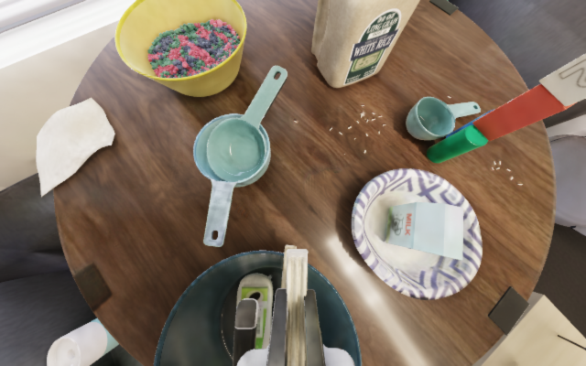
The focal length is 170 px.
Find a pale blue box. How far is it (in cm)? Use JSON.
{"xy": [432, 228], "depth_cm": 17.3}
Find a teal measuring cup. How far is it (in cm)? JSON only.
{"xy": [428, 116], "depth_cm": 27.0}
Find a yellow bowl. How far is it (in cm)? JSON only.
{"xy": [128, 47], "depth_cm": 23.8}
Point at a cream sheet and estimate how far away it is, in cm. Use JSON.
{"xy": [76, 143], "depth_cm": 25.7}
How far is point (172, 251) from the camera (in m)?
0.228
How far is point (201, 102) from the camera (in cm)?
28.2
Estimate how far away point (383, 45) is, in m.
0.235
